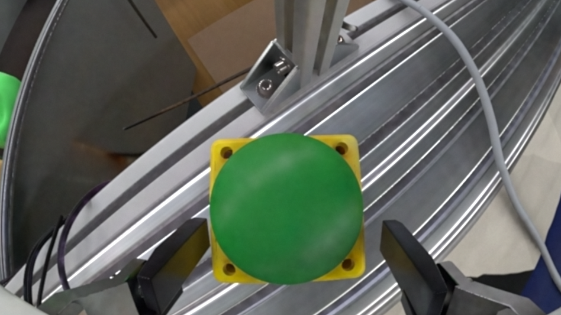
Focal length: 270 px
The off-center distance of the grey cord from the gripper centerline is 15.8 cm right.
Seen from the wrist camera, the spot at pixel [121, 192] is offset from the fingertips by 13.8 cm left.
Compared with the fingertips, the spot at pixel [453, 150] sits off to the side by 12.9 cm right.
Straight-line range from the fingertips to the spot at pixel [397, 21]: 21.1 cm.
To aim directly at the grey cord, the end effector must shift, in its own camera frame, up.
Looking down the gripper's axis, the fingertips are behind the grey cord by 5.9 cm.
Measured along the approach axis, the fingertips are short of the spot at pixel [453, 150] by 7.8 cm.
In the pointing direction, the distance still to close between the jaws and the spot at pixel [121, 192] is 6.1 cm.
